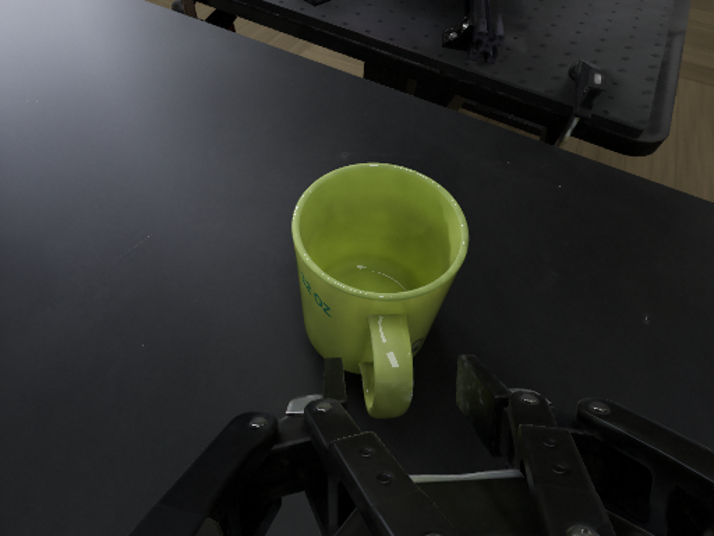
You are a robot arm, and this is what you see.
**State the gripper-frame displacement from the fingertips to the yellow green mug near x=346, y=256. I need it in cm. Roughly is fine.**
left: 2 cm / up: 3 cm / forward: 12 cm

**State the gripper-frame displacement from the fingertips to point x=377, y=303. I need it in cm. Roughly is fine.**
left: 1 cm / up: 3 cm / forward: 1 cm

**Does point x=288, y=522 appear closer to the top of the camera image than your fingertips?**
no

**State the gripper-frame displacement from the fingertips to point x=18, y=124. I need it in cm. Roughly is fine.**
left: 30 cm / up: 14 cm / forward: 25 cm

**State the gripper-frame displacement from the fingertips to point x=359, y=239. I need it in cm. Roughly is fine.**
left: 1 cm / up: 5 cm / forward: 11 cm

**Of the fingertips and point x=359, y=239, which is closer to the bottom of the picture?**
the fingertips

